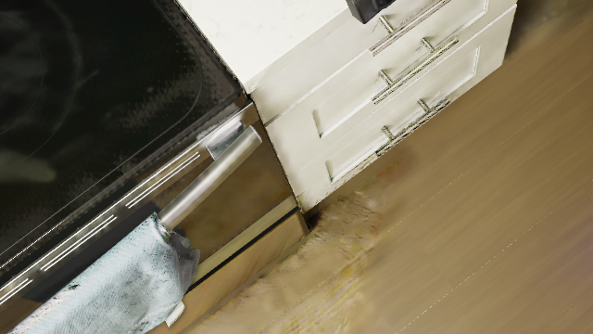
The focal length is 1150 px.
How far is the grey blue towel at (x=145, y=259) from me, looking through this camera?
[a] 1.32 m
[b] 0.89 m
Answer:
a
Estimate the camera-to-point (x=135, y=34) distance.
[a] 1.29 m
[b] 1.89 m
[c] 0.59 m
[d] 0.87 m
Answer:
a
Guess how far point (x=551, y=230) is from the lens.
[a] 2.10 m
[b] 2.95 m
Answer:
a
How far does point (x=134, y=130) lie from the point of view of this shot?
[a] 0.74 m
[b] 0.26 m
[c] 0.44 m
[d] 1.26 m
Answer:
d
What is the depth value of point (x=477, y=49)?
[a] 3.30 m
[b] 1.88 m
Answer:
b
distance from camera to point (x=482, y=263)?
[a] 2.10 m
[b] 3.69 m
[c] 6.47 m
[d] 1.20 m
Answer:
a
